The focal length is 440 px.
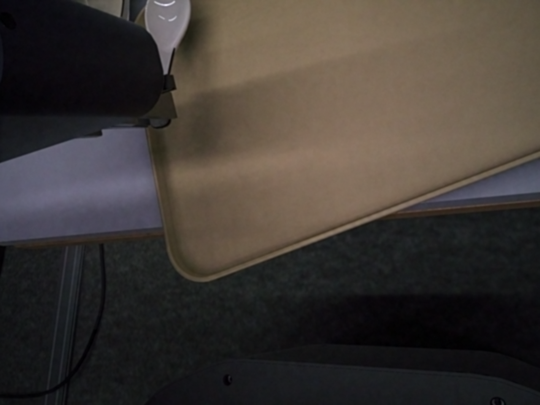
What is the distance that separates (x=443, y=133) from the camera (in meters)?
0.27

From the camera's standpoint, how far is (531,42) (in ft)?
0.85

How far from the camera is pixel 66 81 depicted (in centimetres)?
15.3

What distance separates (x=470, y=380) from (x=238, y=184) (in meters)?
0.28

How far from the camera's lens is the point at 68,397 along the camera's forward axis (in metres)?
1.16

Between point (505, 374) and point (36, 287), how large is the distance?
50.44 inches

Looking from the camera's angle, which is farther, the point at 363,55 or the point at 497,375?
the point at 497,375

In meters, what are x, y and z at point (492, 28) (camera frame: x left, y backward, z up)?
(-0.137, -0.272, 0.107)

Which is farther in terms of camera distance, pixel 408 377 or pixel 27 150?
pixel 408 377

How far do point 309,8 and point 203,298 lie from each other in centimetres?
82.0

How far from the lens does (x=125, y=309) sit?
1.14m

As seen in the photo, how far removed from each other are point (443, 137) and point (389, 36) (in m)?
0.08

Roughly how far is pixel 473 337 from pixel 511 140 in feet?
2.05

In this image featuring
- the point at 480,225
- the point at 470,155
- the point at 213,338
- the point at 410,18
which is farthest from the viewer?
the point at 213,338

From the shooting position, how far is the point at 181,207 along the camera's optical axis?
1.149ft

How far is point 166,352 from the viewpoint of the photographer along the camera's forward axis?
1.05 m

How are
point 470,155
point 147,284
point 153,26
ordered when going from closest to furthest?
point 470,155 → point 153,26 → point 147,284

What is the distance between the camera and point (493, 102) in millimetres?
262

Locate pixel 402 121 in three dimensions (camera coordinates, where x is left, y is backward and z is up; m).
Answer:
(-0.086, -0.284, 0.052)

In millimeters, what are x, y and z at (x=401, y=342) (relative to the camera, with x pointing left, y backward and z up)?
(-247, -823, -262)

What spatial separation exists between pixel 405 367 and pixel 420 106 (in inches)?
11.09

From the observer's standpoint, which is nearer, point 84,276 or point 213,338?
point 213,338

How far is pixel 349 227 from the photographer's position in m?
0.27
